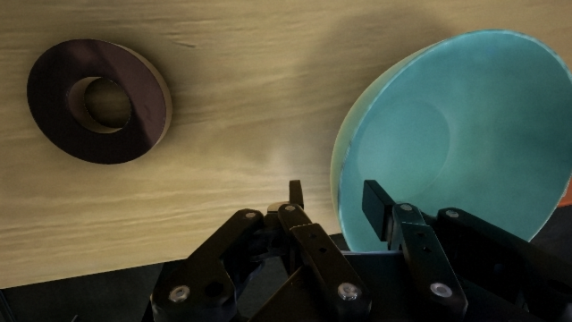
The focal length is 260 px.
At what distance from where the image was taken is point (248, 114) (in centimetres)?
19.7

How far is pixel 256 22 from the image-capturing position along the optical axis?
0.587 feet

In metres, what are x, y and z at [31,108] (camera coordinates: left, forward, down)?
(0.149, 0.154, -0.031)

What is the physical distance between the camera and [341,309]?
0.219 feet

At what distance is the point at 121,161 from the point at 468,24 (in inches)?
10.78

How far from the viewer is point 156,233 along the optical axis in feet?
0.694

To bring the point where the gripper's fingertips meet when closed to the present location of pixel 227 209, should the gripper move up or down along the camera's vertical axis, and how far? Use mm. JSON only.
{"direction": "down", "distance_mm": 20}

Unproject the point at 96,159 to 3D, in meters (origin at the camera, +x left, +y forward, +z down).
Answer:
(0.121, 0.169, -0.001)

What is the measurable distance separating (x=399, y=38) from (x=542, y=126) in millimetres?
119

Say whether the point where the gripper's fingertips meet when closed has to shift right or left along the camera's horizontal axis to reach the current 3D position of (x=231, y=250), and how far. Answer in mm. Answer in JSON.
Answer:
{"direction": "left", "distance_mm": 50}

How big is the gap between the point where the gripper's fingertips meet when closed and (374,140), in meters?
0.073

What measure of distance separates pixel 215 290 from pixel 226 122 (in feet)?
0.445

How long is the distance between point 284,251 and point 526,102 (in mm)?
202

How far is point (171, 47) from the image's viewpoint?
0.174 m

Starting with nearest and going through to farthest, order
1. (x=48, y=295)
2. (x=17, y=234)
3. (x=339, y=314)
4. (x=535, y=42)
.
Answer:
(x=339, y=314) → (x=535, y=42) → (x=17, y=234) → (x=48, y=295)

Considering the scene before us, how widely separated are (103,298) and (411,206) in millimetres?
1365

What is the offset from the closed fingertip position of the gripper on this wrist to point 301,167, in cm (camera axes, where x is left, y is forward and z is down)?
(1.7, 4.4, -1.5)

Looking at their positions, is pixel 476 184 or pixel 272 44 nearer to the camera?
pixel 272 44

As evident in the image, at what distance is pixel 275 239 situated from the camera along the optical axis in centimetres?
12.2

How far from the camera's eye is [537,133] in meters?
0.192

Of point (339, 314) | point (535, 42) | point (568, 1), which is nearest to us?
point (339, 314)

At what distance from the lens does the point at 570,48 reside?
228mm

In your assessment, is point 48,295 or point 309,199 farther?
point 48,295

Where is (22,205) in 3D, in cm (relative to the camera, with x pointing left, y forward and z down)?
(18.8, 18.8, 3.2)

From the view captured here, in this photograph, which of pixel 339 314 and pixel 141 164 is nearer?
pixel 339 314

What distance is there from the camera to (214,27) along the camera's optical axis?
17.5cm

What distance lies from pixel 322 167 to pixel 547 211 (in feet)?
0.537
